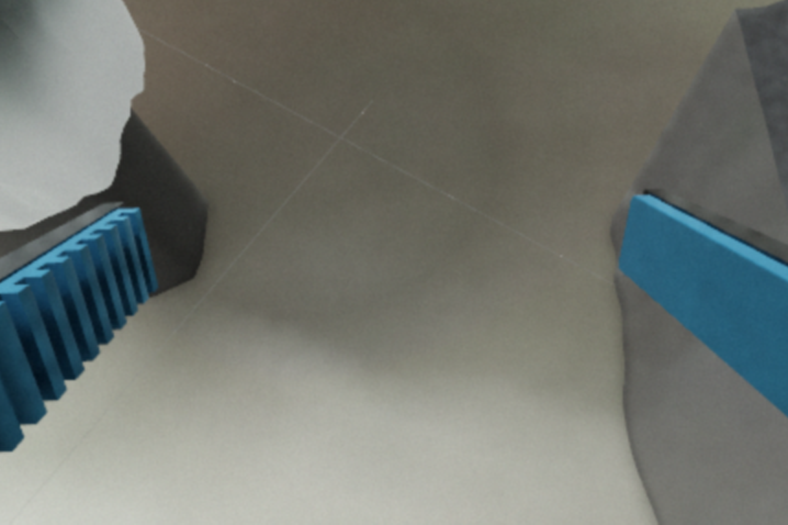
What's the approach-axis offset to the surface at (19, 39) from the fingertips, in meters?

approx. 0.276 m

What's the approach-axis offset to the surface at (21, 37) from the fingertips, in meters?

approx. 0.280 m

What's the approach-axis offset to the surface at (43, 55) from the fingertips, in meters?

approx. 0.300 m

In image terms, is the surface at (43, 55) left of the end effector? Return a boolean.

true

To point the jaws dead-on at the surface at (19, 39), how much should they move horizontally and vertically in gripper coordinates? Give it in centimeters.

left: 24.8 cm, up: 4.1 cm

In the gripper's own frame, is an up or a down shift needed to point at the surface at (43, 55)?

up

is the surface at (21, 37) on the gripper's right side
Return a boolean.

false

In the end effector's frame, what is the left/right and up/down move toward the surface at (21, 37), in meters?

left: 0.249 m, up: 0.042 m

